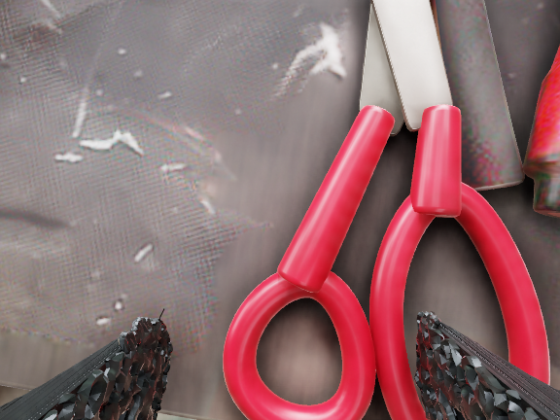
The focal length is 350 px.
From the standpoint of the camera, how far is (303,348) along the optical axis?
104 millimetres

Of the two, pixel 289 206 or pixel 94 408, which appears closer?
pixel 94 408

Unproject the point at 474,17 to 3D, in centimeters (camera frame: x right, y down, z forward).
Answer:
(5.8, -5.7, 10.2)

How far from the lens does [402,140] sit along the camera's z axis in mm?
105

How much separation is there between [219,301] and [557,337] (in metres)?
0.10

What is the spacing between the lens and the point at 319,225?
0.302ft

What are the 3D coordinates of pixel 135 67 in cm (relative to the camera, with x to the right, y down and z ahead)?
(-4.5, -4.5, 11.1)

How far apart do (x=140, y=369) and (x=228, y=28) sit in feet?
0.33

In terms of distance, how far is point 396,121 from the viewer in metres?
0.10

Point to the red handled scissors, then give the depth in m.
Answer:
(413, 69), 0.098 m

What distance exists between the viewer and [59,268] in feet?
0.36

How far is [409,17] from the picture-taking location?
99 millimetres

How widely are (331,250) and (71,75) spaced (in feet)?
0.32

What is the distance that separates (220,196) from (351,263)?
4.5 centimetres

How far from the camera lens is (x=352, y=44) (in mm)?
108

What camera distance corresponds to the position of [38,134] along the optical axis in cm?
11.2

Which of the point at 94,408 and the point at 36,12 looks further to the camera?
the point at 36,12
